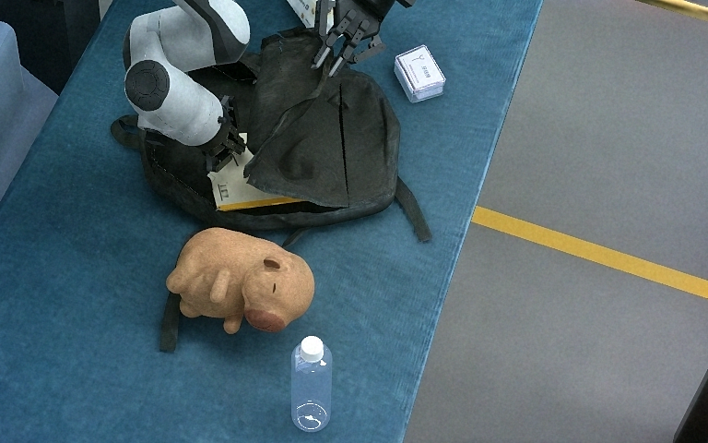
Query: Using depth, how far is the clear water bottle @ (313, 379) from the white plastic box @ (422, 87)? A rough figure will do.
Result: 2 ft.
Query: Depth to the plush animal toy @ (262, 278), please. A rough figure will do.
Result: 7 ft.
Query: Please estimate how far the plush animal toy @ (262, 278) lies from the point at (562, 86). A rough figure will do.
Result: 5 ft.
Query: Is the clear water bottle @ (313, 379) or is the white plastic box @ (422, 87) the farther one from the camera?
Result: The white plastic box.
